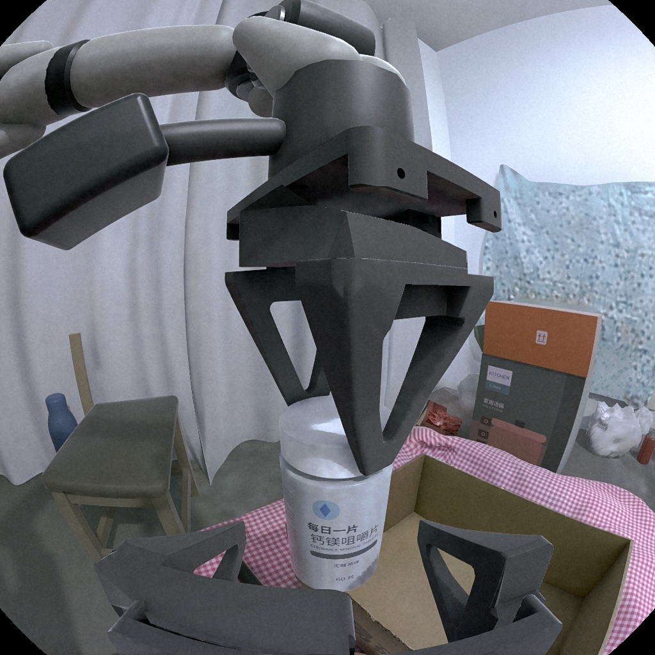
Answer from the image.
The picture puts the spot at pixel (310, 584) at a depth of 11.4cm.
The estimated depth of the spot at pixel (629, 254) from the camera is 89.4cm.
Measured from the camera, the spot at pixel (55, 395) is 69.6cm away.
Relative to the camera, the spot at pixel (169, 522) sits at a depth of 47.6cm.
Of the spot at pixel (606, 141) and the spot at pixel (433, 442), the shallower in depth is the spot at pixel (433, 442).
Looking through the camera, the spot at pixel (390, 377) is about 157.2cm away.
